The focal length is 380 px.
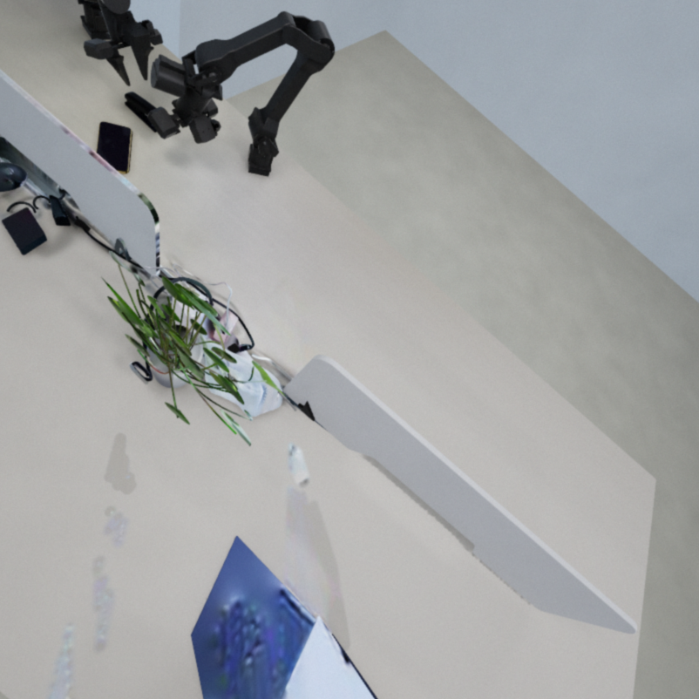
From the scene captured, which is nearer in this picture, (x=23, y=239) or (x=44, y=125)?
(x=44, y=125)

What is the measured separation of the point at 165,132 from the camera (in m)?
0.88

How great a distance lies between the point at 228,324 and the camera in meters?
0.82

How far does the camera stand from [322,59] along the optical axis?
844mm

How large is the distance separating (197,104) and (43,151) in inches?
13.63

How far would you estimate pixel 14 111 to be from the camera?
67.0cm

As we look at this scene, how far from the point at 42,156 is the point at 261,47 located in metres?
0.52

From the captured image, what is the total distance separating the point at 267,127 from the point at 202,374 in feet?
2.52

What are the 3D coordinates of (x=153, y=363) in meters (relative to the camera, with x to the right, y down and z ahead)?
(-0.378, 0.026, 0.697)

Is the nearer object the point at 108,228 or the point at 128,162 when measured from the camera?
the point at 108,228

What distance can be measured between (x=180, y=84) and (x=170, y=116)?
0.11m

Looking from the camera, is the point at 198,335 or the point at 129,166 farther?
the point at 129,166

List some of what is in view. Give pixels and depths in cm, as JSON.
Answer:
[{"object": "flat black adapter", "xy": [27, 223], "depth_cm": 76.4}, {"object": "green potted plant", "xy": [166, 351], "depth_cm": 62.8}, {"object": "grey desk partition", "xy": [10, 116], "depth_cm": 69.0}, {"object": "black mouse", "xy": [3, 175], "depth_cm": 76.8}]

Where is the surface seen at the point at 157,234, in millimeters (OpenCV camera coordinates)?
(-383, -228, 713)

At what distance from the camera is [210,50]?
781mm

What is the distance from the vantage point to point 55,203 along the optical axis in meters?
0.80

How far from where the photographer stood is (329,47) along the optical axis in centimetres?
82.8

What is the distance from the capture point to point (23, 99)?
0.63 m
